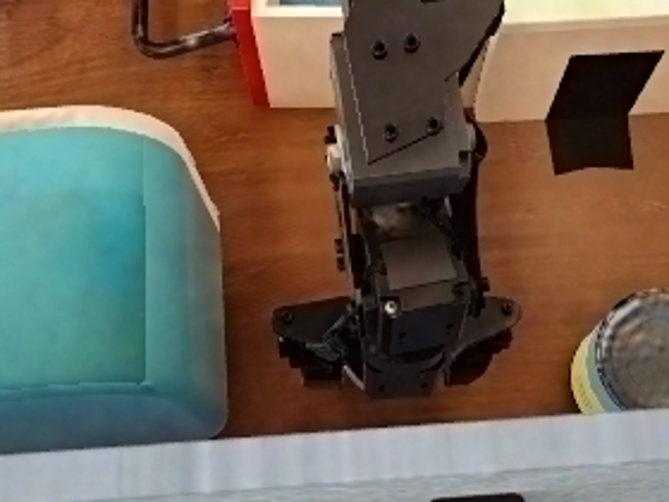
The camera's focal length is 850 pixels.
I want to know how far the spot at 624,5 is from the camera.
14.7 inches
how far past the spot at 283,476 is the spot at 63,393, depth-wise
5.6 inches
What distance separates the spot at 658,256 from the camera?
17.3 inches
